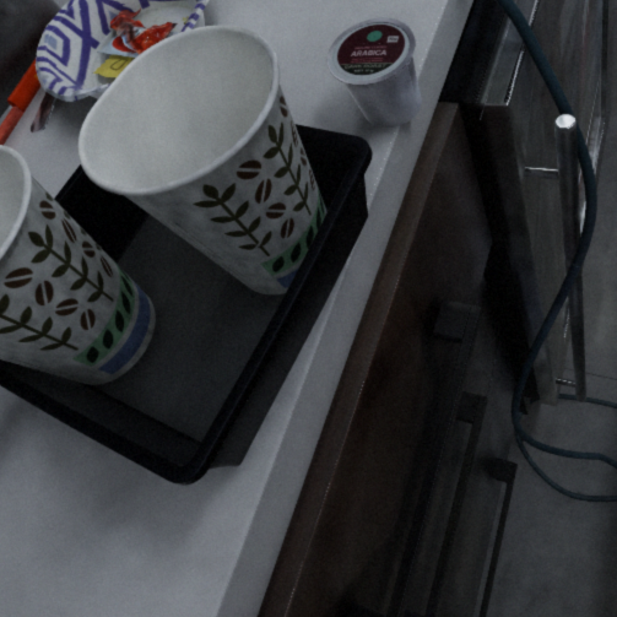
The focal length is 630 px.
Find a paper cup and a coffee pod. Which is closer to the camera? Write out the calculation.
Paper cup: at (221, 177), depth ≈ 23.6 cm
Coffee pod: at (364, 58), depth ≈ 34.2 cm
Comparison: 23.6 < 34.2
Closer: paper cup
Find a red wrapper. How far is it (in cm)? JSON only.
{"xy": [130, 31], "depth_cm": 48.4}
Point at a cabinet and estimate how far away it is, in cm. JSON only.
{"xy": [368, 421], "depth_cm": 34.8}
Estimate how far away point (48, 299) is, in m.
0.27
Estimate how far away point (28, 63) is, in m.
0.52
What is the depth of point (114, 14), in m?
0.51
